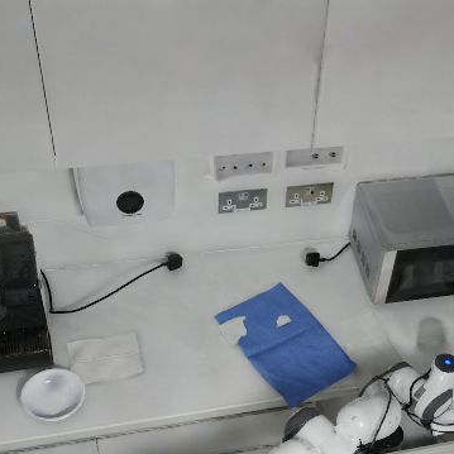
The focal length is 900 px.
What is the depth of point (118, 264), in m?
2.730
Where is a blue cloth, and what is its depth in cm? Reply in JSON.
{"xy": [312, 364], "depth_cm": 257.3}
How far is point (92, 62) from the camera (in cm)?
186.8
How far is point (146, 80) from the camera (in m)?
1.936
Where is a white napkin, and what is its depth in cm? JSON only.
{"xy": [385, 352], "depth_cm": 264.1}
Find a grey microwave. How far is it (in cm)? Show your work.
Pixel: (406, 234)
Endpoints: (429, 178), (442, 295)
Size in pixels = √((442 − 429)² + (295 − 178)²) = 118 px
Physical size ≈ 36.3 cm
Depth = focal length × physical size / size in pixels = 900 × 36.3 / 118 = 276.9 cm
